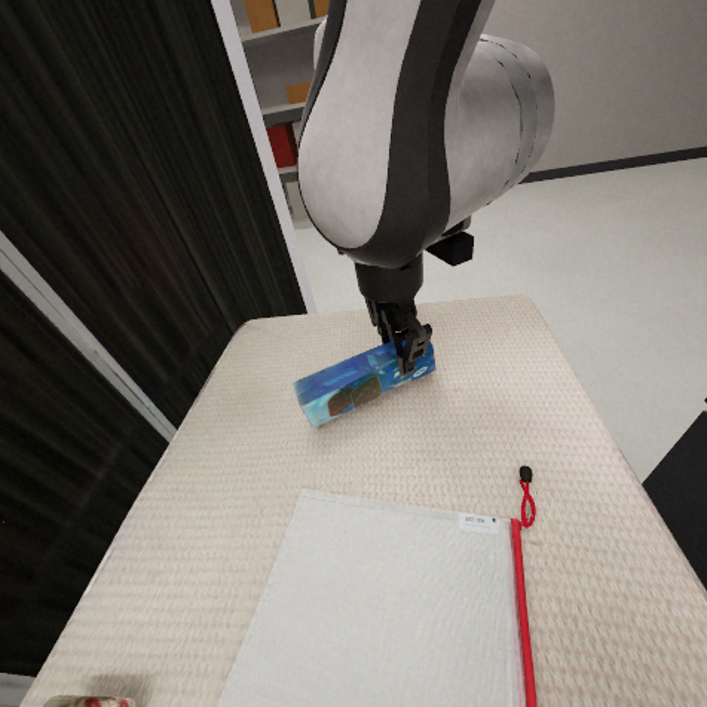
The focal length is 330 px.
**Question:** closer to camera: the blue cookie box seen at (318, 394) or pixel (314, 596)?
**Answer:** Pixel (314, 596) is nearer the lens.

**Question:** Estimate how far from the lens pixel (389, 581) is. No need to be exact.
**Answer:** Roughly 12 inches.

**Question:** Need the closer of pixel (429, 551) and pixel (551, 116) to the camera.
**Answer:** pixel (551, 116)

**Question:** whether pixel (385, 378) is farther from the viewer than pixel (348, 170)
**Answer:** Yes.

**Question:** Please tell me the depth of pixel (397, 251) as seen from the camera. No need to be exact.
**Answer:** 7 inches.

**Question:** How long would a straight line from pixel (385, 378) to the blue cookie box seen at (318, 394) be? No need to be exact.
**Answer:** Approximately 4 inches.

**Question:** How far off is pixel (389, 581) from pixel (429, 551)? No need to be exact.
**Answer:** They're about 2 inches apart.

